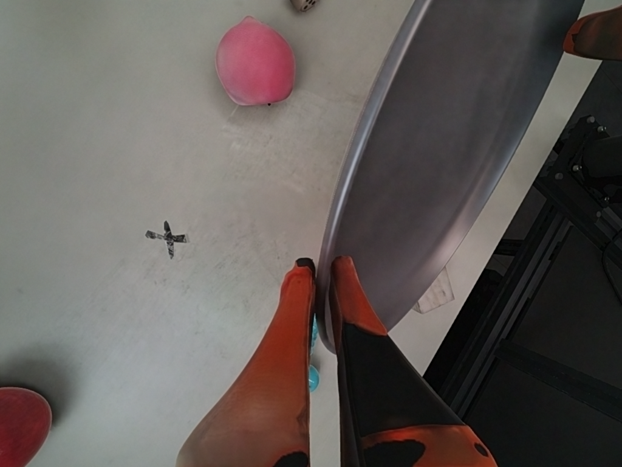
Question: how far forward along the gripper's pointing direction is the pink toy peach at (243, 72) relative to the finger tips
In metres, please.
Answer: The pink toy peach at (243, 72) is 0.21 m ahead.

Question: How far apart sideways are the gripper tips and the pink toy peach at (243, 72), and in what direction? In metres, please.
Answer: Best guess: 0.07 m left.

